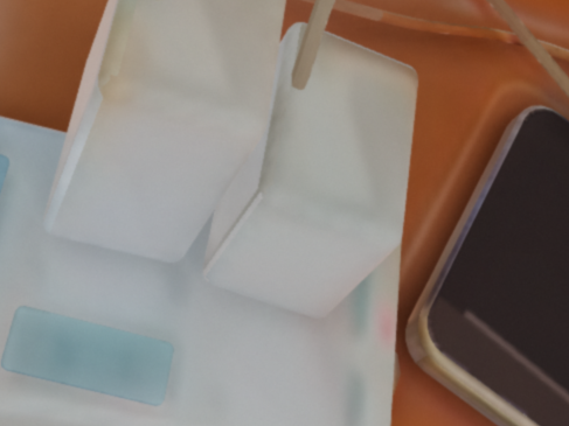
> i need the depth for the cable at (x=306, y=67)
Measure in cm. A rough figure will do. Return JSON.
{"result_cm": 21}
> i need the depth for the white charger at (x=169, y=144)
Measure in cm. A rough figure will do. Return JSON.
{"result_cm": 19}
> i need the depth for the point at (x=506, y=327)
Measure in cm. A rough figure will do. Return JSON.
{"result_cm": 28}
